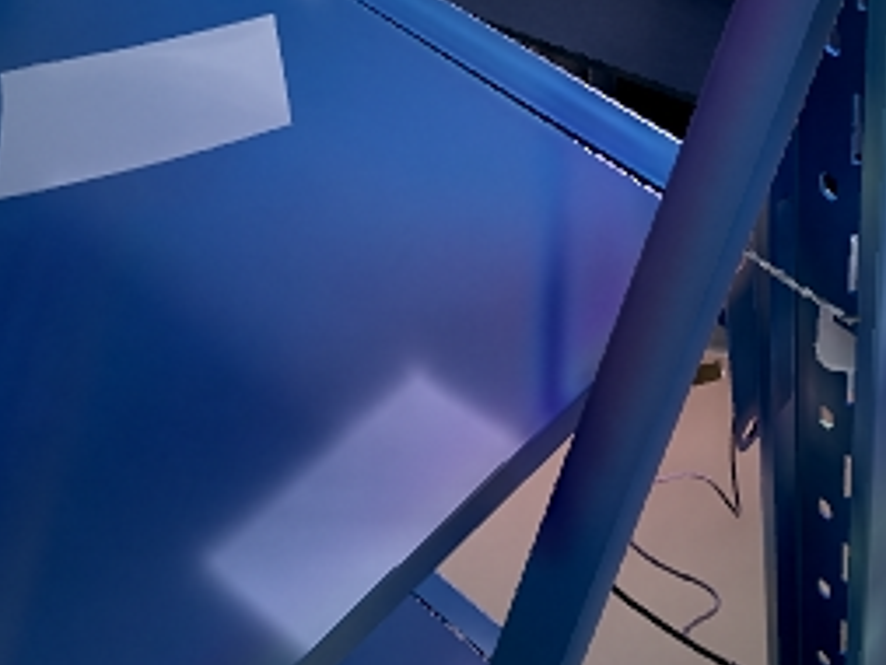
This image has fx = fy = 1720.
**Question:** How long do you think the translucent bag at pixel [78, 145] is?
1) 9.6 cm
2) 17.0 cm
**Answer:** 1) 9.6 cm

**Question:** depth from camera for the translucent bag at pixel [78, 145]
1) 31.9 cm
2) 57.3 cm
**Answer:** 2) 57.3 cm

